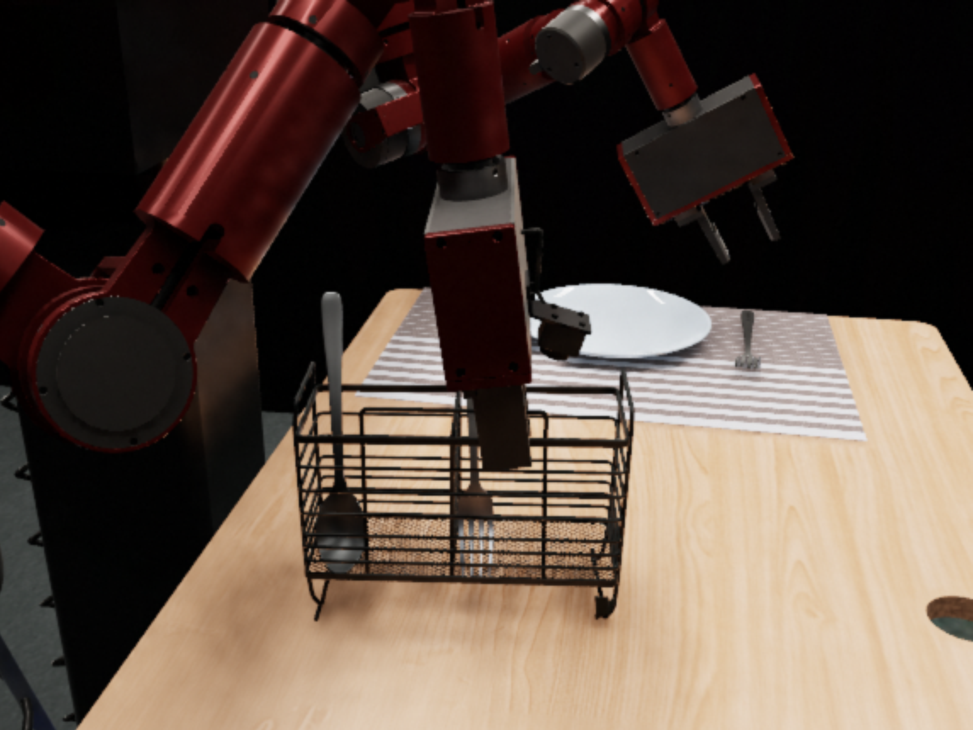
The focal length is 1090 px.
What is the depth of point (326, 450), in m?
0.92
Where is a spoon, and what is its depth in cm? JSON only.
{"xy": [331, 304], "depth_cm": 72.7}
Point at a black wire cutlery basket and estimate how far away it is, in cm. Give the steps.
Location: (605, 601)
Opposite edges: (297, 491), (626, 500)
Apparent size = √((626 - 297)² + (500 - 491)²) = 329 px
Real size ≈ 20.6 cm
Depth = focal length × real size / apparent size = 1090 × 20.6 / 329 = 68.2 cm
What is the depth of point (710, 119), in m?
1.06
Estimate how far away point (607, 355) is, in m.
1.05
